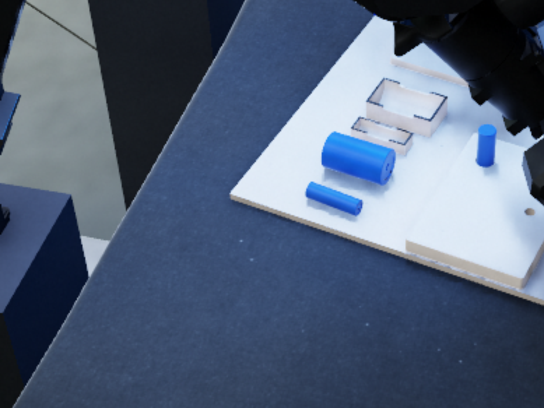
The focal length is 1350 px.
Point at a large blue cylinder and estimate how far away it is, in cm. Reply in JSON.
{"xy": [361, 154], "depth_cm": 116.7}
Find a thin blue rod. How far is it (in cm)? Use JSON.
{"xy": [313, 190], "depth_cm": 115.7}
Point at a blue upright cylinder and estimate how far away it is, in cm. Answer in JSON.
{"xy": [483, 159], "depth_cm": 118.0}
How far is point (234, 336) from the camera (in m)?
1.061
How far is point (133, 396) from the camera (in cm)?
101.4
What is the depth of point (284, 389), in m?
1.024
